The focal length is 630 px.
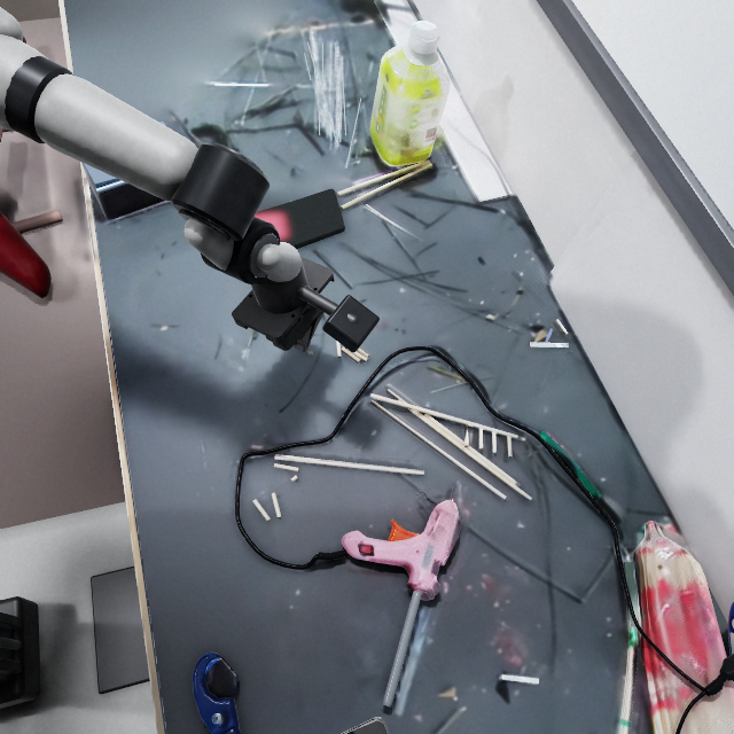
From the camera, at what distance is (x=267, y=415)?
2.471ft

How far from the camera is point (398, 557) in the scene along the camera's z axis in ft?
2.191

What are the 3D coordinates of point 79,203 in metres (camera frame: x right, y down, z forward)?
(-0.816, -0.464, 1.801)

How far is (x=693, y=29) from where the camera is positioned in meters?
0.581

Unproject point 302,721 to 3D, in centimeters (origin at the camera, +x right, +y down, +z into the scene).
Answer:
(-6.2, 34.2, 61.1)

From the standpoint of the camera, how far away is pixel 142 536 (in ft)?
2.221

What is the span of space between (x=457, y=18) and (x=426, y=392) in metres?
0.627

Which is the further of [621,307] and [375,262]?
[375,262]

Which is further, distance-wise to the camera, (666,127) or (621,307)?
(621,307)

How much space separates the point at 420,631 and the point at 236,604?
7.55 inches

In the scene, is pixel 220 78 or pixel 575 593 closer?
pixel 575 593

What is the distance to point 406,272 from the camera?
2.847 feet

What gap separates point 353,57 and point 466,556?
82.2cm

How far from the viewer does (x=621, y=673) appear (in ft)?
2.156

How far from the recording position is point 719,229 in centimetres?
59.7

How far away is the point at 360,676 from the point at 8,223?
1531mm

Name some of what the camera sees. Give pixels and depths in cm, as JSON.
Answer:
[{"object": "black glue gun cord", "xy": [251, 544], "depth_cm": 67.8}, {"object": "blue pipe cutter", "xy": [218, 678], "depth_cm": 61.1}, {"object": "pink glue gun", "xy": [400, 544], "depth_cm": 67.3}]

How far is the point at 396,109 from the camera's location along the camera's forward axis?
2.798 feet
